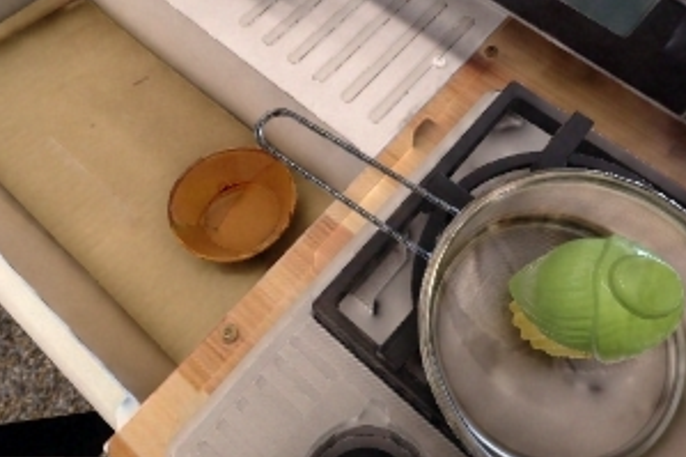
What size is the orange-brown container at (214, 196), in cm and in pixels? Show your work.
Actual size ≈ 8.0 cm
Edge pixels: (168, 204), (295, 204)
Apparent size = 295 - 168 = 127 px
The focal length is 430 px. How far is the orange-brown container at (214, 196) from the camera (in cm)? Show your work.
Distance from the camera = focal length × actual size / apparent size = 430 × 8.0 / 127 = 27.1 cm
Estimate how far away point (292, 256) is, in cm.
18.8
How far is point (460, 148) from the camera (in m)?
0.18
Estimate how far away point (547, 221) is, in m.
0.16
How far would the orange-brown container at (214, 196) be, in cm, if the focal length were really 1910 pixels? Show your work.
Distance from the camera = focal length × actual size / apparent size = 1910 × 8.0 / 127 = 120.3 cm
